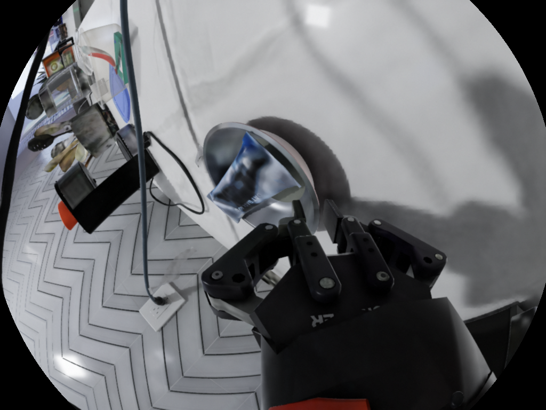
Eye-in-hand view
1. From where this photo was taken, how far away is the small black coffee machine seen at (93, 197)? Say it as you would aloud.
three hundred fourteen millimetres
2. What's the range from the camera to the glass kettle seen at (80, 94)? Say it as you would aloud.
three hundred seventy-eight millimetres
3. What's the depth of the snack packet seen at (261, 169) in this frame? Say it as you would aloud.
one hundred thirty-seven millimetres
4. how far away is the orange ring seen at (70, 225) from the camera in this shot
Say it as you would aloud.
two hundred sixty-seven millimetres
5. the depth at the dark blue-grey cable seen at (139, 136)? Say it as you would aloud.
one hundred eighty-four millimetres
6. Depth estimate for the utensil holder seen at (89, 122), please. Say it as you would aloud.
four hundred ten millimetres
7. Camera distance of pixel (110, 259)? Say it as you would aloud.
four hundred forty millimetres
